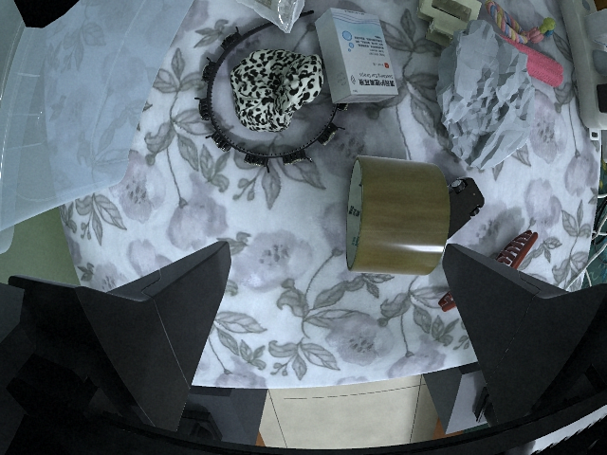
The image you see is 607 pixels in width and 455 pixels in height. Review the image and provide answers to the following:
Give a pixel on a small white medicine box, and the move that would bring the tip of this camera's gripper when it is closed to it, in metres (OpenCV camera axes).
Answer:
(356,60), offset (0.023, -0.129, 0.068)

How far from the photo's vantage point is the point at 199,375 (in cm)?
31.8

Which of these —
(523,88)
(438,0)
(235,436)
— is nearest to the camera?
(523,88)

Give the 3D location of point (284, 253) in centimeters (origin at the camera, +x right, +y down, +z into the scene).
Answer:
(-1.8, 2.4, 26.6)

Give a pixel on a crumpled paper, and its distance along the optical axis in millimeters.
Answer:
(499,82), 162 millimeters

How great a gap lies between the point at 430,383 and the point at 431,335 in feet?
0.761

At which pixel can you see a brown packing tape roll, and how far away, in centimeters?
(398, 193), 16.8 centimeters

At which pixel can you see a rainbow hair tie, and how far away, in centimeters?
[522, 39], 17.6 centimeters

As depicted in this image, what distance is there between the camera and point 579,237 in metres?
0.242

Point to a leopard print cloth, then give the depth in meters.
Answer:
[255,80], 0.202 meters

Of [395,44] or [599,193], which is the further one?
[599,193]

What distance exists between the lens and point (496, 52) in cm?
15.4

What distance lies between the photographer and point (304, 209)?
0.834 feet

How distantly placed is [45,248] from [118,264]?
17.7 centimetres

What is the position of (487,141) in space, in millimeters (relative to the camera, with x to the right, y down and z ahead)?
(143, -67, 189)

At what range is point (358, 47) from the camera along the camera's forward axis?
18.1 centimetres

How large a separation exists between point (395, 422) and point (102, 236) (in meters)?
1.315

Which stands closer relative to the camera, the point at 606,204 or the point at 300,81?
the point at 300,81

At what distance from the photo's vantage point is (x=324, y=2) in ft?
0.667

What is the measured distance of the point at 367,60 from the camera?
0.185 metres

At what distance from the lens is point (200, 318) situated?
86 mm

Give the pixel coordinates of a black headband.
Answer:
[206,76]

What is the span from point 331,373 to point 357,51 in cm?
31.6
